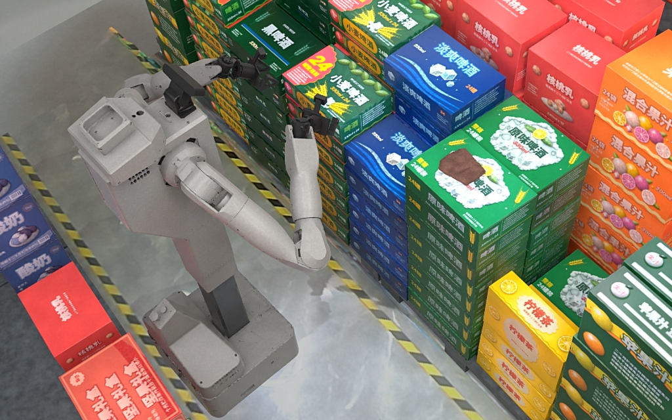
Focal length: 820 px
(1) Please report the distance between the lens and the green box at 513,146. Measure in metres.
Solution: Around 3.05 meters.
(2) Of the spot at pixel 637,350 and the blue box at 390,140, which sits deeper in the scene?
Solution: The blue box at 390,140.
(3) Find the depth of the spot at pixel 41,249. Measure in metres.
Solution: Around 3.41 meters.
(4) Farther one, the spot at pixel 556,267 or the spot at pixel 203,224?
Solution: The spot at pixel 556,267.
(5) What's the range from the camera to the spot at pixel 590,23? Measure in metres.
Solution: Around 3.17 meters.
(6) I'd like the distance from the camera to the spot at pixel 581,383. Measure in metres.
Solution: Around 2.82 meters.
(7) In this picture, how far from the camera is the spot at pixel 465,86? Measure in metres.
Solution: Around 3.09 meters.
